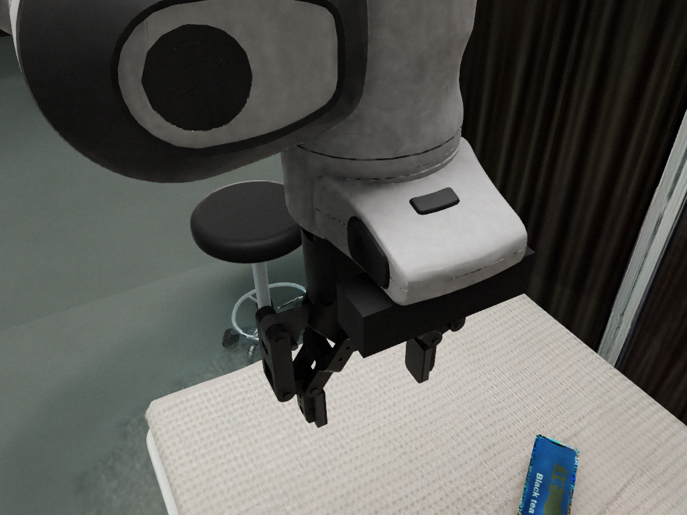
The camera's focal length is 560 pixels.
[request] What is the Euclidean distance between the long blue box near (554,467) and point (414,265)? Roughly is fine.
[reply] Estimated: 0.51 meters.
[request] Quick one: point (323,43) or the long blue box near (554,467), which is farther out from the camera?
[reply] The long blue box near (554,467) is more distant.
[request] Farther one, point (542,451) or point (435,151)?
[reply] My answer is point (542,451).
[request] how far point (280,316) from point (281,86)
Roughly is fine.
[reply] I'd say 0.16 meters.
[request] I want the depth gap: how far behind point (414,265) is point (280,316)? Roughly is fine.
[reply] Roughly 0.10 meters farther from the camera.
[request] Would point (305,194) be more than 0.45 meters from the camera in this shot? True or false?
[reply] False.
[request] how far away is point (281,86) from the camera in this shot
Roughly is fine.
[reply] 0.18 meters, roughly.
